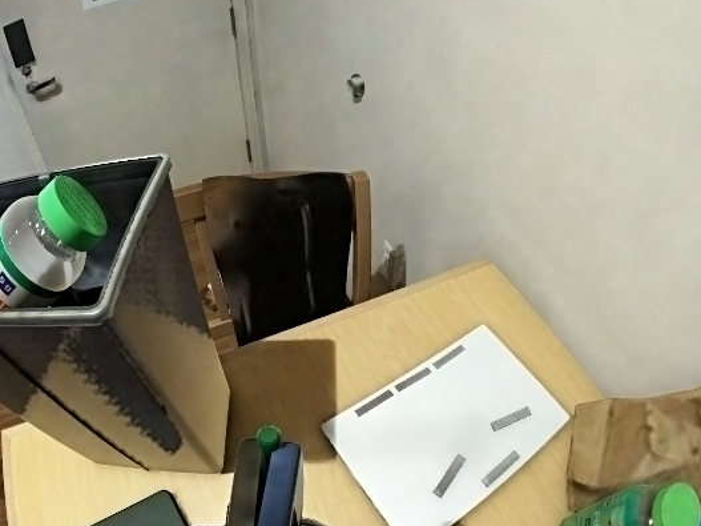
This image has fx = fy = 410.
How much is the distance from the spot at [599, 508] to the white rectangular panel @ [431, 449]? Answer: approx. 22.1 centimeters
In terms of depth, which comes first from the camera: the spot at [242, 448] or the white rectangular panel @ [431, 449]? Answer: the spot at [242, 448]
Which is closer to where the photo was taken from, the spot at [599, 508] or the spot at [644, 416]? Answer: the spot at [599, 508]
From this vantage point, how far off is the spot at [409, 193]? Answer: approx. 92.2 centimeters
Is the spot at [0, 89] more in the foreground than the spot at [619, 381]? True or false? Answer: false
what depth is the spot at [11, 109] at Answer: approx. 115.4 centimeters
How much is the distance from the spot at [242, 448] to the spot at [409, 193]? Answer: approx. 86.5 centimeters
